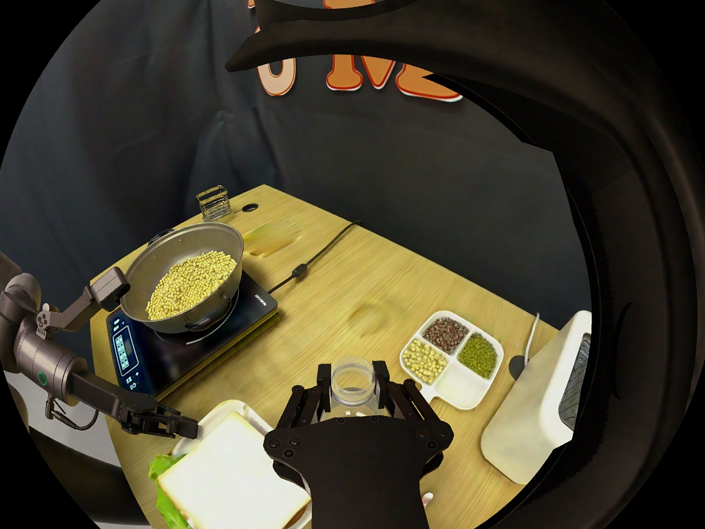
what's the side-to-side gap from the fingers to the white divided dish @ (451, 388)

17.1cm right.

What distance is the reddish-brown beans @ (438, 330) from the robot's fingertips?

32.0cm.

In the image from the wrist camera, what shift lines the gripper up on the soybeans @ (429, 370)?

13.7cm right, 15.6cm down.

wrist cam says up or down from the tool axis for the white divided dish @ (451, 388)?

Down.

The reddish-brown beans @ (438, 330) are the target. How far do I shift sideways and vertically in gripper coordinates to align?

17.5cm right, 12.4cm down.

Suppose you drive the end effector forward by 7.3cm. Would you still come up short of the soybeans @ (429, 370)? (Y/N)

Y.

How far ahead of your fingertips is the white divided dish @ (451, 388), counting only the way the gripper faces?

13.5cm.

